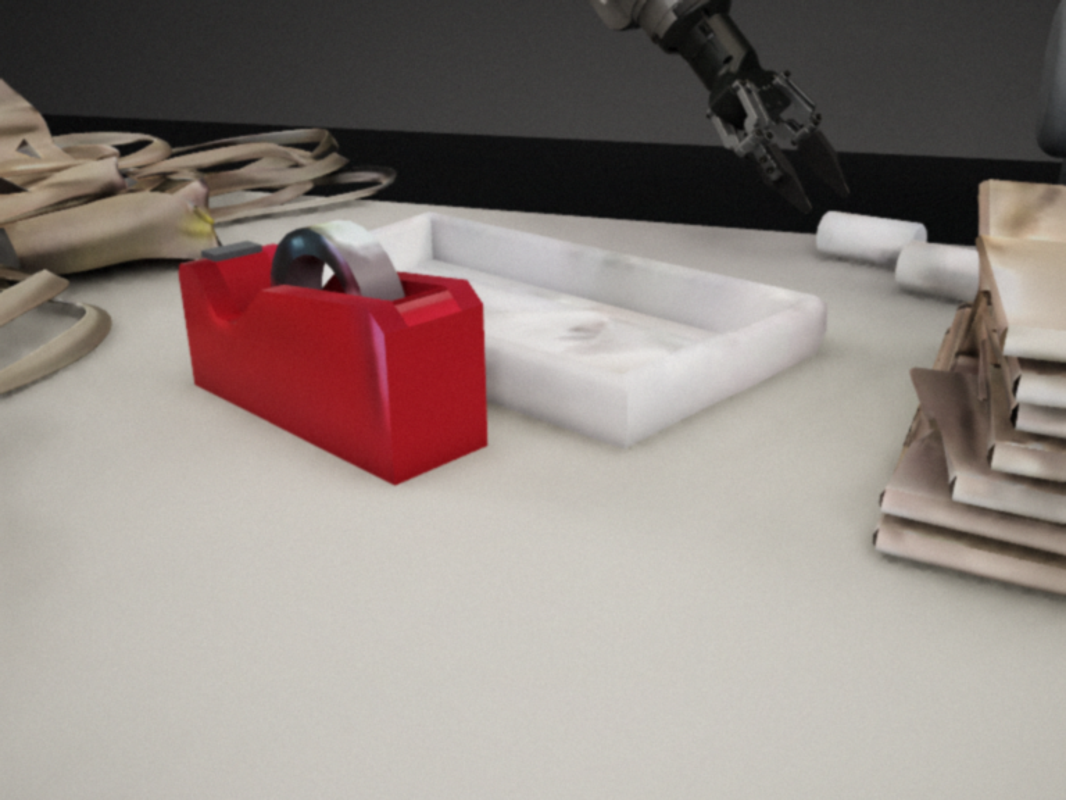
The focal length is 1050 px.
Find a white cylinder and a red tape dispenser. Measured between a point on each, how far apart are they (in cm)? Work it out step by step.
White cylinder: at (883, 242), depth: about 81.6 cm
Red tape dispenser: at (283, 349), depth: about 53.1 cm
Offset in the image plane: about 41.0 cm
Depth offset = 81.6 - 53.1 = 28.5 cm
Total distance = sqrt(offset in the image plane^2 + depth offset^2) = sqrt(41.0^2 + 28.5^2) = 49.9 cm
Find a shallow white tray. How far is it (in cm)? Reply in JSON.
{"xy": [585, 325], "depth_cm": 69.9}
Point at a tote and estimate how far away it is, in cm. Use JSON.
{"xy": [70, 352], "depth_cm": 65.0}
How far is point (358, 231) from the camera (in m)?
0.521
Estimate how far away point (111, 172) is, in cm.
82.0
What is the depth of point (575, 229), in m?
0.955
